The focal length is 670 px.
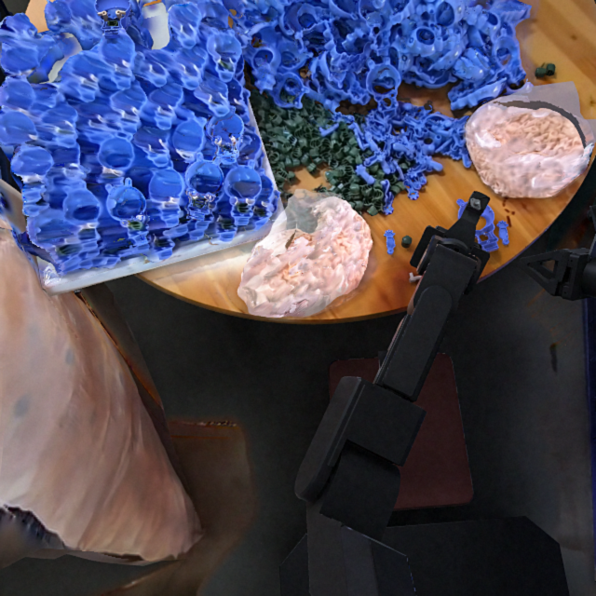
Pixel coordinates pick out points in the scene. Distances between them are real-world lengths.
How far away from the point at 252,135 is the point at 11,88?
412 mm

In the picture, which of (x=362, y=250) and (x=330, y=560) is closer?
(x=330, y=560)

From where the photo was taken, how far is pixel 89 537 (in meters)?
1.32

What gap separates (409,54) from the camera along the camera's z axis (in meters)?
1.20

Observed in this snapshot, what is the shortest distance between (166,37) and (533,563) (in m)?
1.31

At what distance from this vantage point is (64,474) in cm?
115.1

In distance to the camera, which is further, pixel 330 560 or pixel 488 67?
pixel 488 67

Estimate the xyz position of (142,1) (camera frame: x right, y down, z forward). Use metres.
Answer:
(-0.296, -0.563, 1.268)

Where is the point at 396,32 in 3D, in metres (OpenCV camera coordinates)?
(0.179, -0.484, 1.217)

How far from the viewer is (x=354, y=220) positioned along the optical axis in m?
1.12

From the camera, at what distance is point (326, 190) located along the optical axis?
1.16 meters

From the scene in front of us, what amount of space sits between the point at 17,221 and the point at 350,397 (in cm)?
64.9

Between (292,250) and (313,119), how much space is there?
0.966 ft

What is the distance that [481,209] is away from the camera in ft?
3.11

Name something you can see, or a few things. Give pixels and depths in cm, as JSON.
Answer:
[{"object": "blue plastic assembly", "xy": [199, 209], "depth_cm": 107.3}]

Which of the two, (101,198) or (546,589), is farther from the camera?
(546,589)

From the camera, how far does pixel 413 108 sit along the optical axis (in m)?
1.24

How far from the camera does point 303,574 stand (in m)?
1.42
